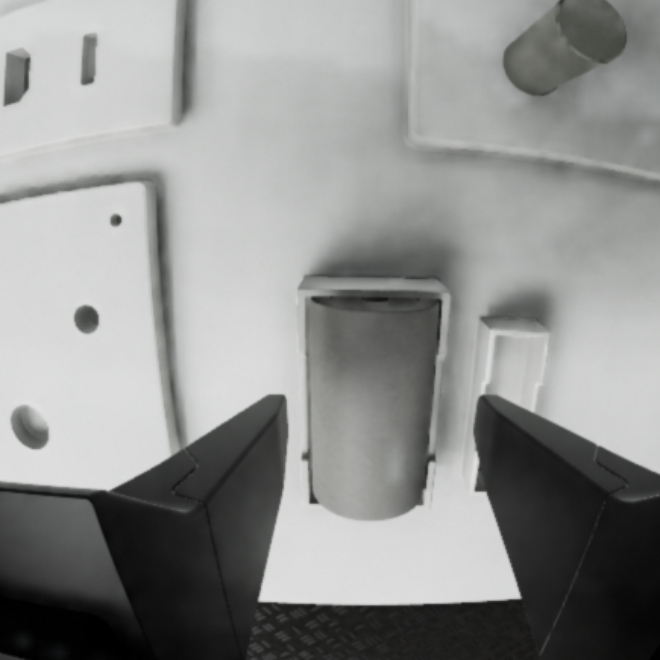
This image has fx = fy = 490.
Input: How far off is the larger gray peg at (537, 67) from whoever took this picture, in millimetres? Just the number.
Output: 96
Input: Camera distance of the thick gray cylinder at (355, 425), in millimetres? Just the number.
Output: 119
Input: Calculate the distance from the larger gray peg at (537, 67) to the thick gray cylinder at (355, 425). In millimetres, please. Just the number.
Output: 96
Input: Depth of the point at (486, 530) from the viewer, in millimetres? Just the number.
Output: 163
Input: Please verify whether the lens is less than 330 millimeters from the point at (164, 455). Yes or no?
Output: Yes
